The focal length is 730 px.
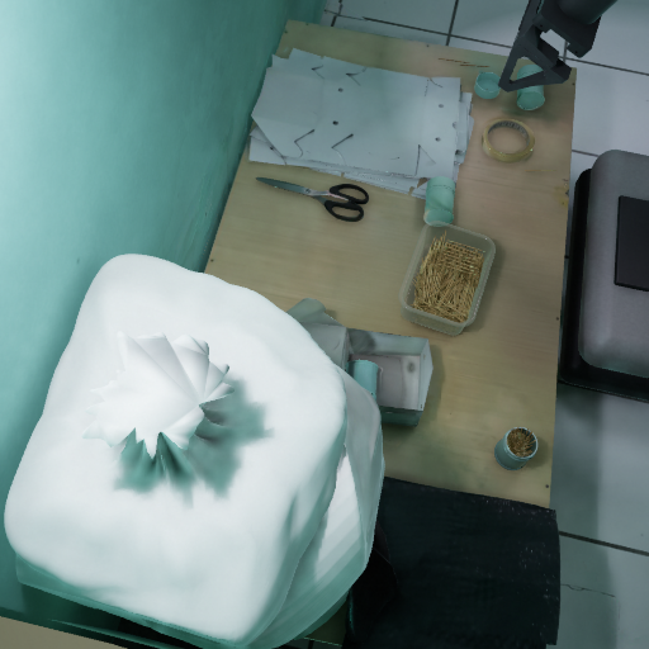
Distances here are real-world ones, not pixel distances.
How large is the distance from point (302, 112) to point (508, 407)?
0.630m

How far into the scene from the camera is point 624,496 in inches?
52.63

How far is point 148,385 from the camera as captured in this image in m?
0.549

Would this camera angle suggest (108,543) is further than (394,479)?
No

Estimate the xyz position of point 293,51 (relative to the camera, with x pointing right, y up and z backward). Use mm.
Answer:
(-59, 516, -1386)

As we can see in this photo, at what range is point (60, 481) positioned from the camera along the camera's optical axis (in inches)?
23.65

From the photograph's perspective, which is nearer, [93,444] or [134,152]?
[93,444]

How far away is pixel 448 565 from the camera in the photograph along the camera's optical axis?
95.4cm

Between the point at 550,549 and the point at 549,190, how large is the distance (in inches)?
24.24

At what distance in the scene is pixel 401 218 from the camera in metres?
1.242

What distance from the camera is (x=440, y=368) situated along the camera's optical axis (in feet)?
3.683

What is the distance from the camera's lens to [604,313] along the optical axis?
1289mm

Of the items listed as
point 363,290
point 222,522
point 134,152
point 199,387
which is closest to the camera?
point 199,387

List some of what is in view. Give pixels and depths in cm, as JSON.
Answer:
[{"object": "large white sack", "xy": [147, 494], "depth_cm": 59.9}, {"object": "mint green holder", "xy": [444, 188], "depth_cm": 121.3}, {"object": "flat white cardboard sheet", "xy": [287, 93], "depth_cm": 132.1}, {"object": "clear toothpick container", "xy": [417, 314], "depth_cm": 112.3}, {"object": "open toothpick holder", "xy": [510, 463], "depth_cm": 103.5}]

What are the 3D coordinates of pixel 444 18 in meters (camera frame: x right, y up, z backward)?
(0.305, 0.779, -1.867)

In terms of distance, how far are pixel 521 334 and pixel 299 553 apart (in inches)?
24.99

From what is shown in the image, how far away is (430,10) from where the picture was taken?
6.158ft

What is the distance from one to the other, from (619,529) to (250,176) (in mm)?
902
